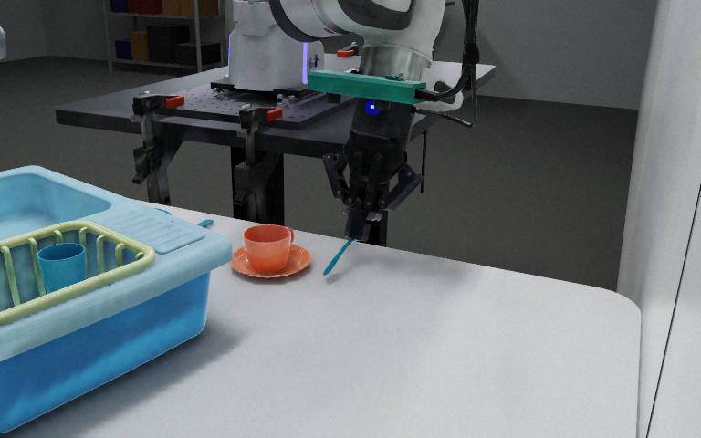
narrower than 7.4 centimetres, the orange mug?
Yes.

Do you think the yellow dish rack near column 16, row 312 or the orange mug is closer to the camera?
The yellow dish rack.

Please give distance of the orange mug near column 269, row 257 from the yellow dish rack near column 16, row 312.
Roughly 32.3 centimetres.

